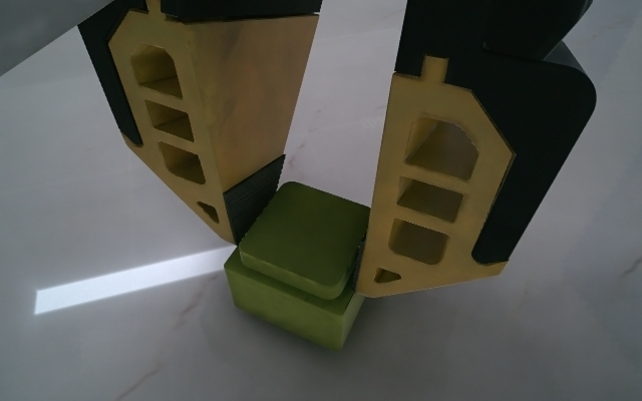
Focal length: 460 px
Seen from the camera, the small green toy brick at x=296, y=258 lies at a depth of 10.7 centimetres.
Relative to the camera, the point at x=345, y=153 sits at a depth of 16.8 centimetres.
From the point at x=52, y=386 to the small green toy brick at x=296, y=258 it is 6.7 centimetres.
Seen from the camera, the point at x=322, y=374 lies at a depth of 11.4 centimetres.
The photo places the point at x=86, y=389 at a depth of 11.1 centimetres.
